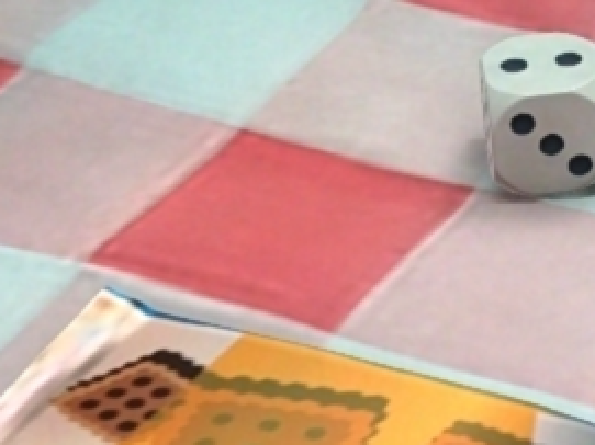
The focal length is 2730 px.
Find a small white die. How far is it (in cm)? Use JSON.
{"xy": [530, 130], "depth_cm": 38.4}
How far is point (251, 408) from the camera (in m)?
0.321
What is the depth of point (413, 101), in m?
0.413
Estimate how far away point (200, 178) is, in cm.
40.2
